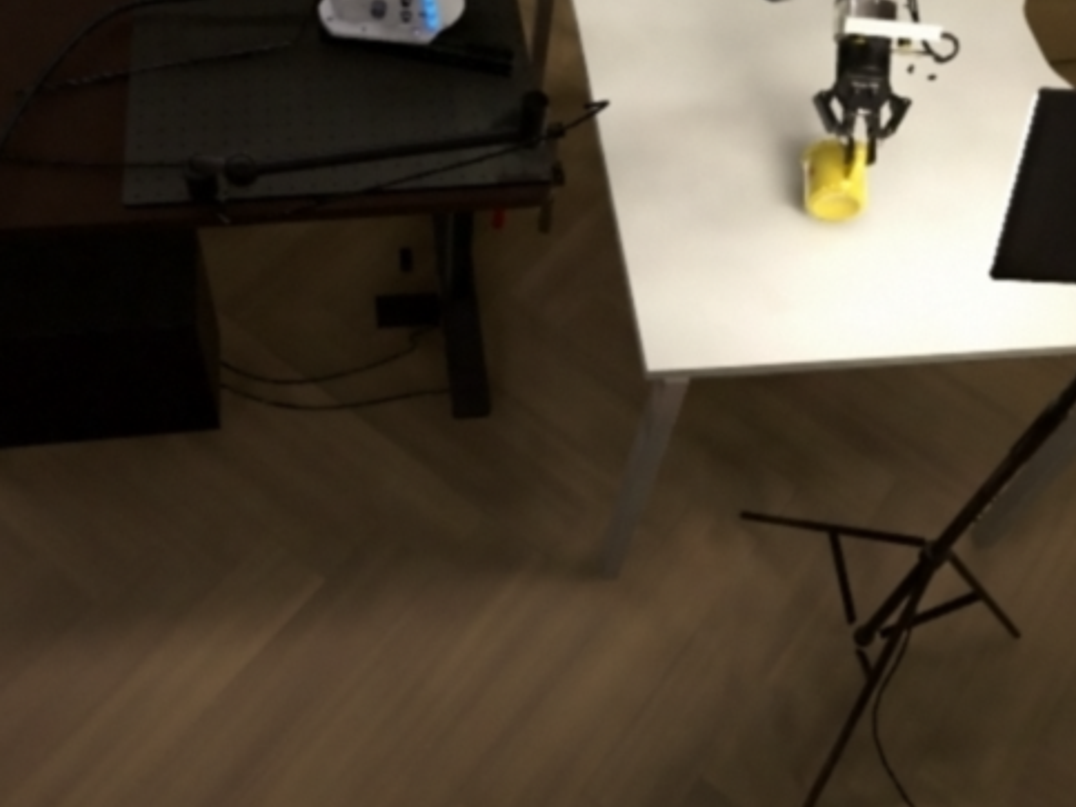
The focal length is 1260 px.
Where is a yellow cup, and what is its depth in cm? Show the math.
Location: (830, 196)
Edges: (804, 181), (866, 181)
Span in pixels = 866 − 804 = 62 px
Actual span ≈ 8.6 cm
Distance = focal length × actual span / span in pixels = 1260 × 8.6 / 62 = 174.8 cm
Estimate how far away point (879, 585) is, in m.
2.298
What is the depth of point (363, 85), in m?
1.884
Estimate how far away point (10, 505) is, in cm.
227.7
